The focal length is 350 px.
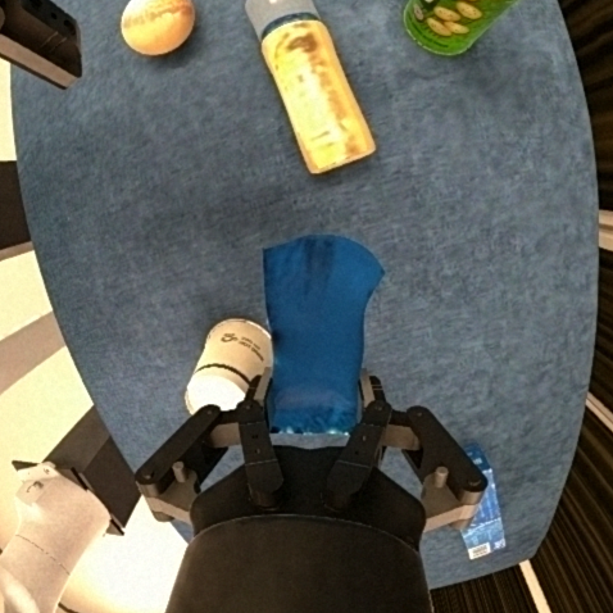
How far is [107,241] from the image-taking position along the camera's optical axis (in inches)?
12.01

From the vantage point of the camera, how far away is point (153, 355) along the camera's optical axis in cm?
34.3

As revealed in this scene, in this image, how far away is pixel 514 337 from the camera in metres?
0.309

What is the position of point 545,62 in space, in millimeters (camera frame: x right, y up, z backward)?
(224, 236, -215)

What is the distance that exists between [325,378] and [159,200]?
22.6 centimetres

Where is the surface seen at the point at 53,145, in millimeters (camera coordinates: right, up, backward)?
(-275, 168, -274)

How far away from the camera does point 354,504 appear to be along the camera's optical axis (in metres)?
0.102

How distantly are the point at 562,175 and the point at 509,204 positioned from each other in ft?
0.232

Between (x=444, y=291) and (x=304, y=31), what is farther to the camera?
(x=444, y=291)

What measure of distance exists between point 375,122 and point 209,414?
24.9cm

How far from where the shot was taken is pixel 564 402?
33.2cm

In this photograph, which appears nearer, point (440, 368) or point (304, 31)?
point (304, 31)

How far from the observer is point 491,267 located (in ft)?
0.945

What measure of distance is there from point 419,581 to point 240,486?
2.79 inches

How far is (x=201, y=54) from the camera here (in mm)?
243

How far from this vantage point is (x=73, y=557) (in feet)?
1.161

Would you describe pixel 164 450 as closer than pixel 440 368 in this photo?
Yes
